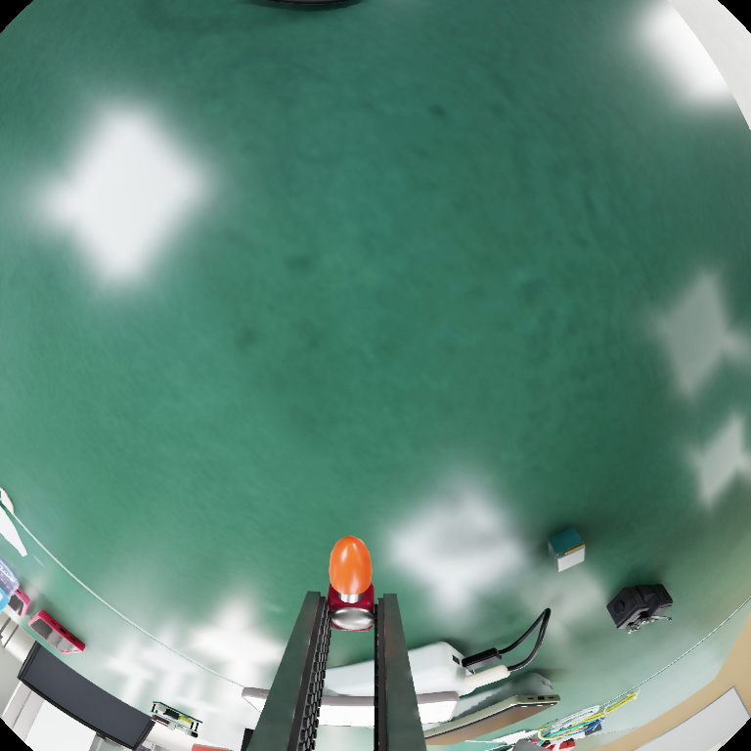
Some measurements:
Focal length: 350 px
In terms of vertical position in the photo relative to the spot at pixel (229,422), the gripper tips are further down.
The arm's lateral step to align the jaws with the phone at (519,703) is 14 centimeters to the right.
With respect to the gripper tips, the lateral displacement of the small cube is 11 centimeters to the right.
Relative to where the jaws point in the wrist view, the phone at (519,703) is 21 centimeters down.
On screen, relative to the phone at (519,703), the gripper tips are higher.
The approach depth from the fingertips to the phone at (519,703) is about 7 centimeters.
